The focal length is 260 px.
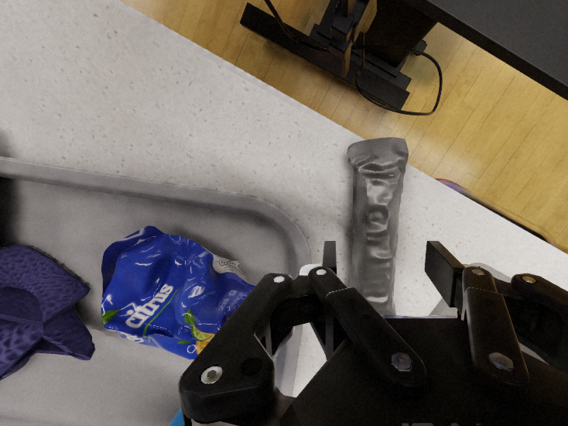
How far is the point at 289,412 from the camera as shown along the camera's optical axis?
66 mm

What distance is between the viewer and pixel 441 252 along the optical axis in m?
0.132

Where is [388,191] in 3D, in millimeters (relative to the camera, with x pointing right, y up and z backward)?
(80, 16, -184)

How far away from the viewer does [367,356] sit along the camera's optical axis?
7.1cm

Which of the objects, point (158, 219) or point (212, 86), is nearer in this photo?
point (212, 86)

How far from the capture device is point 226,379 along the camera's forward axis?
73mm

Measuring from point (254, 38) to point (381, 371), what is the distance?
113.1 centimetres

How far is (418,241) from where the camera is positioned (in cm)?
20.6

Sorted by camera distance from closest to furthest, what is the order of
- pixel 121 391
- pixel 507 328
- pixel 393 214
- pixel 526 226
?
pixel 507 328 < pixel 393 214 < pixel 121 391 < pixel 526 226

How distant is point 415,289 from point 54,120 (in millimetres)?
327

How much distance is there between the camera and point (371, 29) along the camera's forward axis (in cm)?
62.4

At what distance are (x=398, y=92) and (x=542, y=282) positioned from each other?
89.9cm

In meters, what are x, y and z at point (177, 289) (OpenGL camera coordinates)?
(-0.071, -0.053, -0.208)

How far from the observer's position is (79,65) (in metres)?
0.222

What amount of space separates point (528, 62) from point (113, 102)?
1.021 feet

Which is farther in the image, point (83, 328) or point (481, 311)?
point (83, 328)

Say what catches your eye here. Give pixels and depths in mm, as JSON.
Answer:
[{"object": "foil-wrapped bar", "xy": [384, 182], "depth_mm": 182}]

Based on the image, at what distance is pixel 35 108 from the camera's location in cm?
23.9
